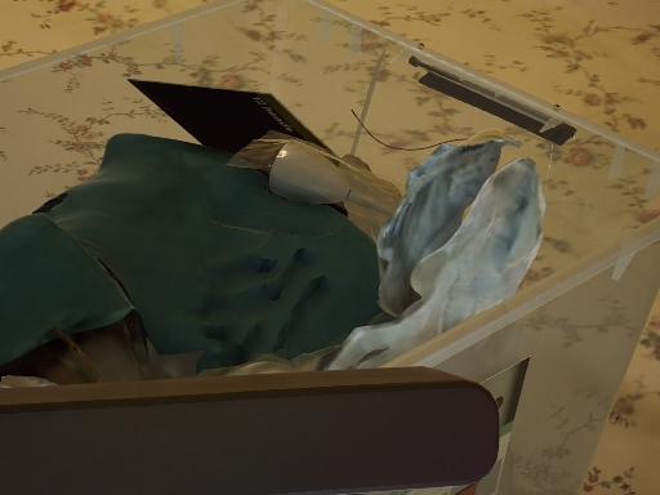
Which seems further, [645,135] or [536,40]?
[536,40]

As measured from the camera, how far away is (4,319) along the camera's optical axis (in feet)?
3.054

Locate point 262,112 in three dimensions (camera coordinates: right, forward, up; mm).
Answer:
(-44, 1196, 87)

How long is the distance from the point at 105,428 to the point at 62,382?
21.36 inches

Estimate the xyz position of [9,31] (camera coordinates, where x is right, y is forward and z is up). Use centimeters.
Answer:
(-30.4, 175.9, 20.5)

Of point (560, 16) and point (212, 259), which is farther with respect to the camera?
point (560, 16)

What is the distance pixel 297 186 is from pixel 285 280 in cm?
9.1

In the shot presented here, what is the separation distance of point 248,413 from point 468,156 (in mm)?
473

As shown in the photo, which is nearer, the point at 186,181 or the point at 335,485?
the point at 335,485

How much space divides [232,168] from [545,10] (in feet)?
2.706

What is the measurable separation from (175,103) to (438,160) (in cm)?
35.3

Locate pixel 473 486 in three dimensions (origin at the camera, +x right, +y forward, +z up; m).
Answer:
(0.087, 1.117, -0.144)

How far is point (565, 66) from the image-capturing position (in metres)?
1.825

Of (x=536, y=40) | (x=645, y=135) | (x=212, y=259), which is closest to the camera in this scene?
(x=212, y=259)

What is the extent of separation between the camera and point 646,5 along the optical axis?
196.5 centimetres

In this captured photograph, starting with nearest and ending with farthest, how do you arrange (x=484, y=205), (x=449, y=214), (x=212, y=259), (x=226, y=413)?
(x=226, y=413), (x=484, y=205), (x=449, y=214), (x=212, y=259)

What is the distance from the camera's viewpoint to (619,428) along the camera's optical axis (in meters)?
1.352

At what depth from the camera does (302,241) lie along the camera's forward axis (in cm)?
111.0

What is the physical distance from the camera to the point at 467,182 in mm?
956

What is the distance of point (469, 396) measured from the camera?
0.511 meters

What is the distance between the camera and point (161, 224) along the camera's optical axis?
1108mm

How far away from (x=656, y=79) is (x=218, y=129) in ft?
2.261

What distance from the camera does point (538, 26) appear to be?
189.3 cm
